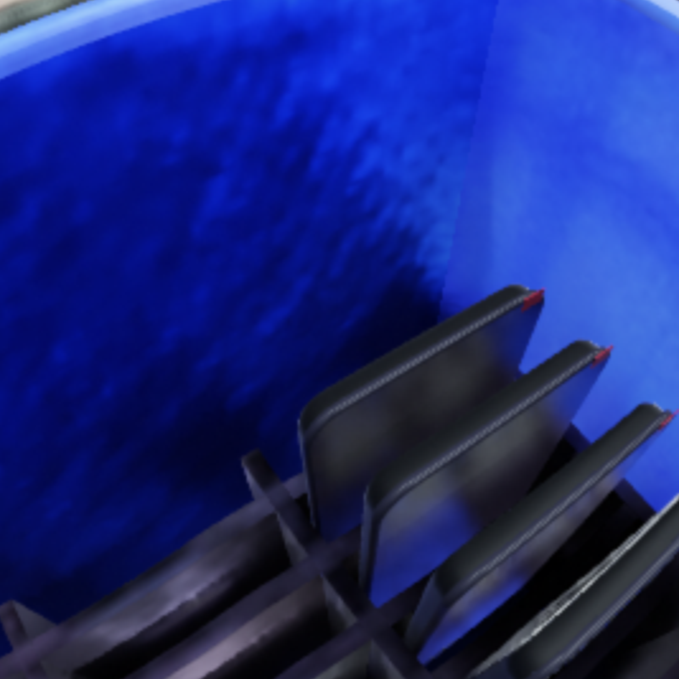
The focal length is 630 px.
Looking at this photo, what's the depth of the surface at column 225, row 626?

15.6 cm

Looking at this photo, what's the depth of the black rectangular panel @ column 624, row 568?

11.2 cm

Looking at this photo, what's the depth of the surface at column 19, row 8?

13.1 cm

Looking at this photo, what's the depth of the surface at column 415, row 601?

16.0 cm

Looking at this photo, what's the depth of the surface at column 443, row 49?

15.7 cm

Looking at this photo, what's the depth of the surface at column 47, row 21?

10.8 cm

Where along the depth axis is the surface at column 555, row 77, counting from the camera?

15.5 cm

